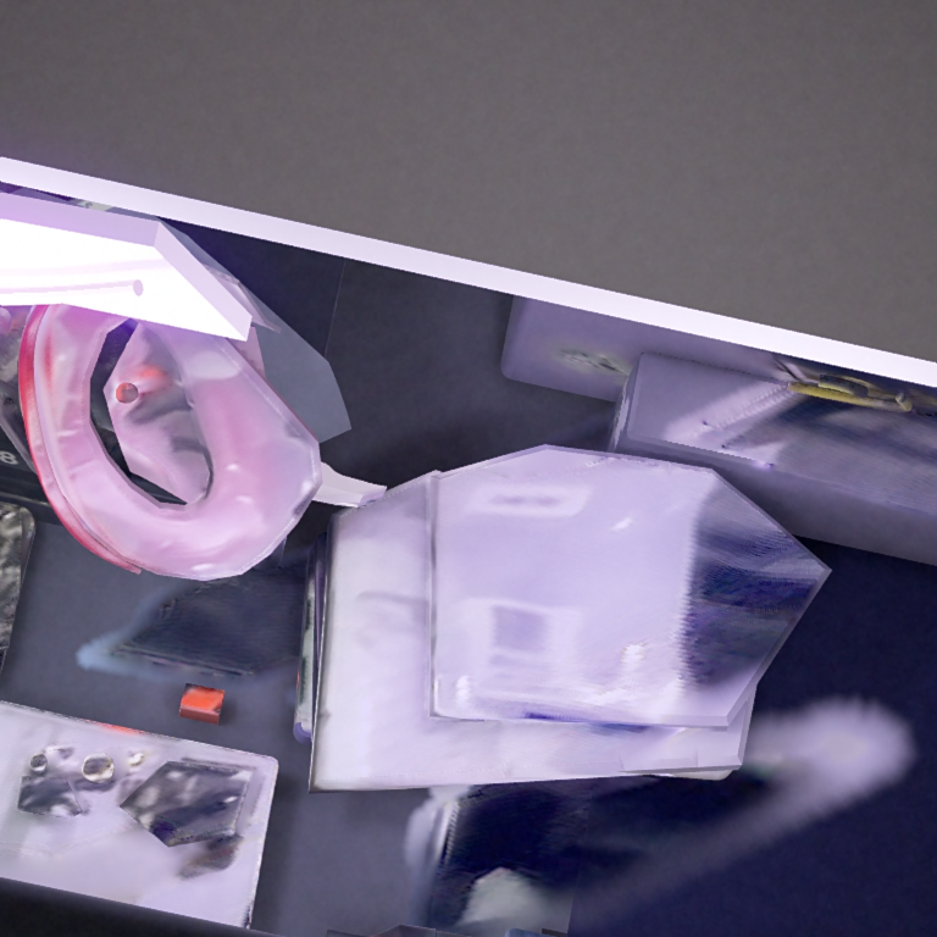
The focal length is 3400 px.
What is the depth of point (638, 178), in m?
0.925
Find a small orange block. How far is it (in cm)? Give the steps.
Position in the image: (204, 702)
Edge pixels: (182, 699), (220, 707)
Apparent size = sqrt((220 - 182)^2 + (707 - 699)^2) = 39 px
Real size: about 1.6 cm
Distance = focal length * real size / apparent size = 3400 * 1.6 / 39 = 139.5 cm
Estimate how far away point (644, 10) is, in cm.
94.2
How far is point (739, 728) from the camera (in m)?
1.329
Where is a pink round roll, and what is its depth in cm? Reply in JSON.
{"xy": [177, 384], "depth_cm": 123.5}
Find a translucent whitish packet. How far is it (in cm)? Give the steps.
Position in the image: (643, 588)
Edge pixels: (429, 579), (816, 593)
Apparent size = sqrt((816 - 429)^2 + (593 - 579)^2) = 387 px
Real size: about 15.3 cm
Distance = focal length * real size / apparent size = 3400 * 15.3 / 387 = 134.4 cm
